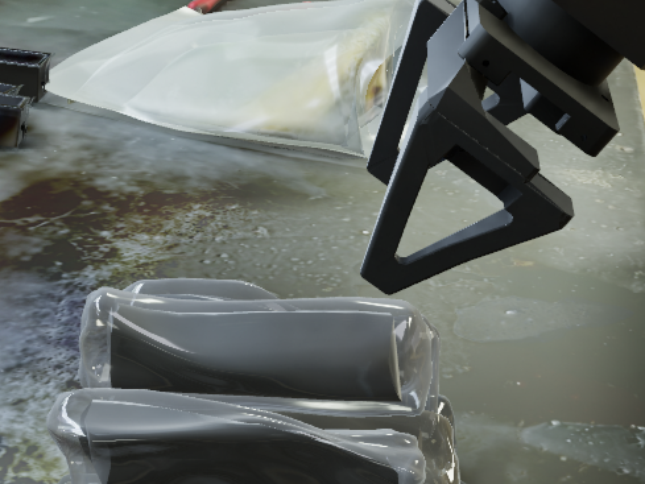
farther of the packed component at 247,344 and the surface at 91,108	The surface at 91,108
closest to lens, the surface at 441,247 or the surface at 245,277	The surface at 441,247
Distance (the packed component at 247,344, the surface at 91,108)	0.85 meters
